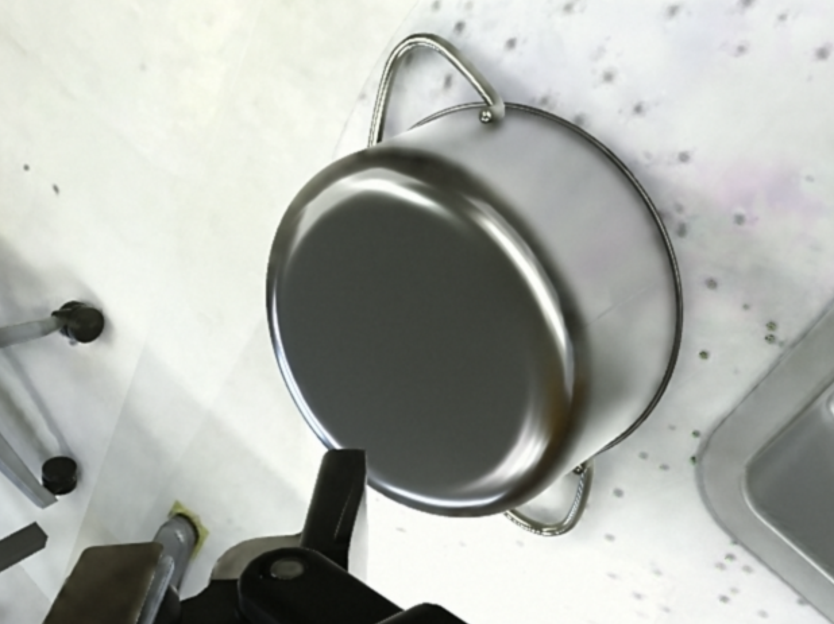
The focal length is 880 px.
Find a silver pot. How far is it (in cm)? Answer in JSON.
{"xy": [512, 348], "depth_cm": 23.4}
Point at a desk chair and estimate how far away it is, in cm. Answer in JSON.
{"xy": [60, 476], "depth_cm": 164.0}
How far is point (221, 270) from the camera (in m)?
1.262
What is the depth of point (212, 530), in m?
1.498
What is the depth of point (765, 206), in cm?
24.7
